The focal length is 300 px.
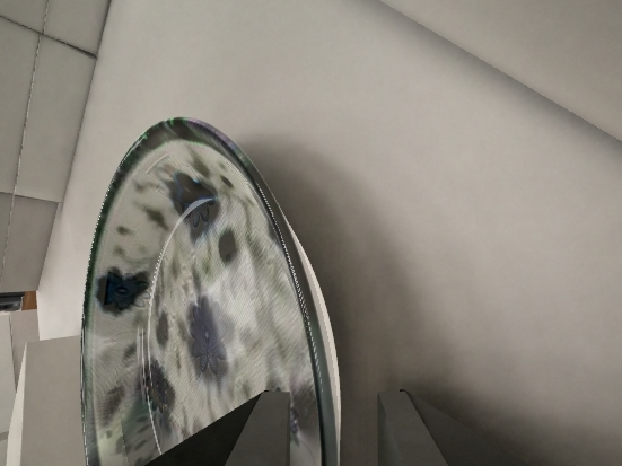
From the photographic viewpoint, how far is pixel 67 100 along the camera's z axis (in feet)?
1.128

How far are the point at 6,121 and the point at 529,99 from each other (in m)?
0.458

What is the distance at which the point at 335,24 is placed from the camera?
0.102 meters

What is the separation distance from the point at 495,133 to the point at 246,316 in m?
0.098

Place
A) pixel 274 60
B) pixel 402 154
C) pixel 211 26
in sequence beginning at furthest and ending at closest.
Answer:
pixel 211 26, pixel 274 60, pixel 402 154

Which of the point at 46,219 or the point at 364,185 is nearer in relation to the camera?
the point at 364,185

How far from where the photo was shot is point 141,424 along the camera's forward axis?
0.545 feet

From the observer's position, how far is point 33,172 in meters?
0.376

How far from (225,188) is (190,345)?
77 mm

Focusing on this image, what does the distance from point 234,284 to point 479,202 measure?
93 millimetres

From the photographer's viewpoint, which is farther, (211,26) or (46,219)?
(46,219)

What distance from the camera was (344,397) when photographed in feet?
0.294

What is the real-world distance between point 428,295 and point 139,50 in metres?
0.275

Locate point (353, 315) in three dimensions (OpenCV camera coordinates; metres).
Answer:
(0.013, 0.025, 0.089)

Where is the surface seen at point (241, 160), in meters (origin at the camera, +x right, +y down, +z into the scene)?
(-0.017, -0.018, 0.077)

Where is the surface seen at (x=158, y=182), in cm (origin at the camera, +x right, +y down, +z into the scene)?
(-7.0, -2.3, 14.7)

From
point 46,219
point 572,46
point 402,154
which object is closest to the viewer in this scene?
point 572,46

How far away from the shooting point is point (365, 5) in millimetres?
94

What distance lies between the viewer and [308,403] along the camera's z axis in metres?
0.091

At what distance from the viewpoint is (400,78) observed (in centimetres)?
8.4

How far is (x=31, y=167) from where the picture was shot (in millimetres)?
372

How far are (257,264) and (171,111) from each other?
0.439ft

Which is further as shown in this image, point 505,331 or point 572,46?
point 505,331
